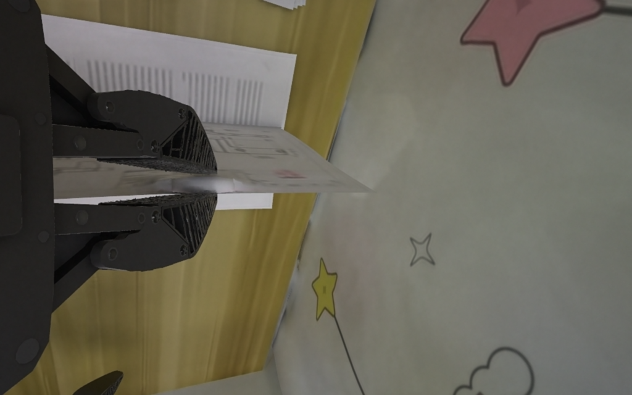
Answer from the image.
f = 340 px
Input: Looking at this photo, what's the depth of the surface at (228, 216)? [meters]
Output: Approximately 0.486 m.
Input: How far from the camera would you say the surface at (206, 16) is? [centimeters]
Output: I'd estimate 34.1 cm.
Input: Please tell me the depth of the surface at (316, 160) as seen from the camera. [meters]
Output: 0.320 m.
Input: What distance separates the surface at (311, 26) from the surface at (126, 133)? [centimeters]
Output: Around 32.7 cm, point to point.
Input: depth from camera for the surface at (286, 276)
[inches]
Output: The surface at (286, 276) sits about 23.8 in away.
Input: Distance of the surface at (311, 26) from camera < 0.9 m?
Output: Yes.
